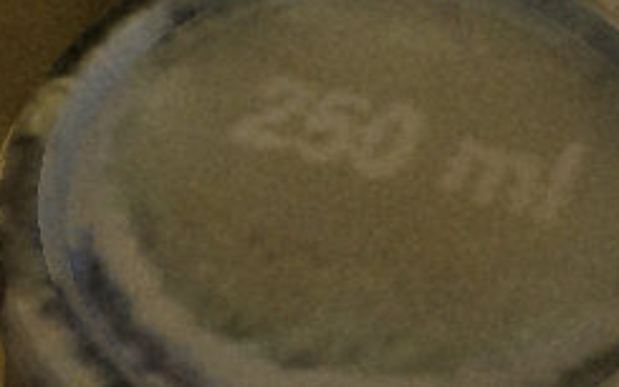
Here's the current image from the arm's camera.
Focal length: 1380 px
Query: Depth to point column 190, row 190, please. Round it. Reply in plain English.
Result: Approximately 9 cm.
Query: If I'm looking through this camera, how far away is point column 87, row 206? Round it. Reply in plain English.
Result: Roughly 9 cm.
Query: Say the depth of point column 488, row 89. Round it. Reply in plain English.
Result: The camera is 9 cm from point column 488, row 89.
